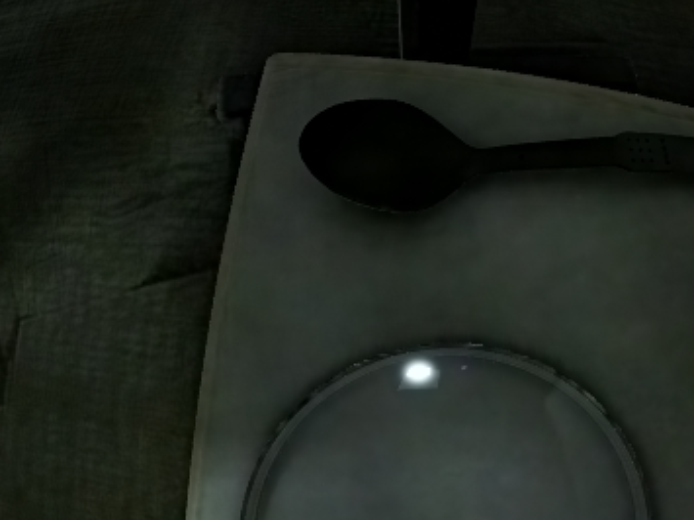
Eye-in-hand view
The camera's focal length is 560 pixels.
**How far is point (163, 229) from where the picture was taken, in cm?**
83.2 cm.

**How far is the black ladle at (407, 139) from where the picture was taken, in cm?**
32.8 cm.

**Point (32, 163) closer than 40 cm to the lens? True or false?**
False.

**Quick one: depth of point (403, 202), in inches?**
12.6 in.

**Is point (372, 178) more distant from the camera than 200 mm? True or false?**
True.

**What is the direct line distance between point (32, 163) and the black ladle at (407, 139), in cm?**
84.1 cm.

